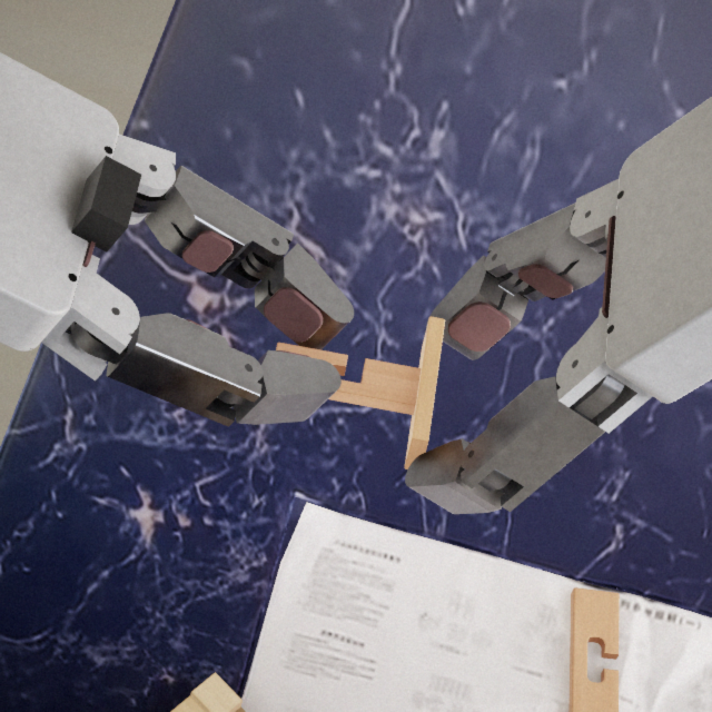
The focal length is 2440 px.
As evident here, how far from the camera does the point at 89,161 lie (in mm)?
1322

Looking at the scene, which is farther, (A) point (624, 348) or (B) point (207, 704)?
(B) point (207, 704)

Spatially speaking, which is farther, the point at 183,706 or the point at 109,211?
the point at 183,706

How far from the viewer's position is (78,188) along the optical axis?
130.7cm

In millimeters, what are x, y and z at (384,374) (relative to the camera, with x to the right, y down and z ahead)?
(16, 10, 1378)

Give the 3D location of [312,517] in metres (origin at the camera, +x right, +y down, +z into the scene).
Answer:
(-0.026, 0.097, 1.468)

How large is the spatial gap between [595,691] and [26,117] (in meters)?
0.471

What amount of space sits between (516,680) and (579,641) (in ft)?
0.146

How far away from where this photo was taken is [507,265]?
137.4cm

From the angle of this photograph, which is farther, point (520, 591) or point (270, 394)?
point (520, 591)

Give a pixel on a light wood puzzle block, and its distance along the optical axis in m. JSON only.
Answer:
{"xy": [207, 692], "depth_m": 1.390}

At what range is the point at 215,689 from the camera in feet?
4.566

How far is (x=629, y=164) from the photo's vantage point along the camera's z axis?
1.317 meters

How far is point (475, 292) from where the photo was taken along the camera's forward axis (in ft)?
4.568

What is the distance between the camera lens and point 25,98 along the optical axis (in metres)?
1.320

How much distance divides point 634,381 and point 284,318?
0.771 ft

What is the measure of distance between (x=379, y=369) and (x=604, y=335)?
0.172 meters

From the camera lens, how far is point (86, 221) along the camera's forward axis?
4.200ft
